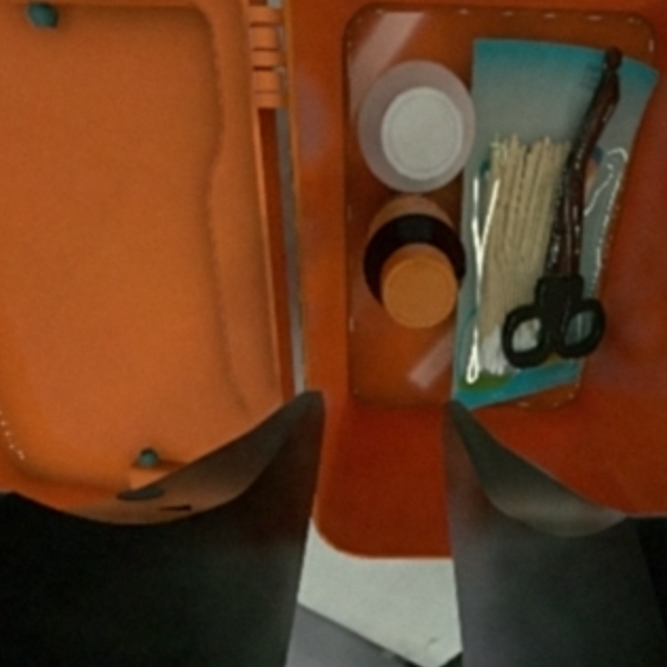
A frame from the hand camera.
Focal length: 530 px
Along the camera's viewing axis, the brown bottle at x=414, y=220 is 22.2 cm out.
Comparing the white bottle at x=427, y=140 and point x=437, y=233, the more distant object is point x=437, y=233.
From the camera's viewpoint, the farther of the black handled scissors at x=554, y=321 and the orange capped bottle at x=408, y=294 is the black handled scissors.
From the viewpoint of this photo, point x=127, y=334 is 23.4 cm away.
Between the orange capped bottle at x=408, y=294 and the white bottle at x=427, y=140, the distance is 5.2 cm.
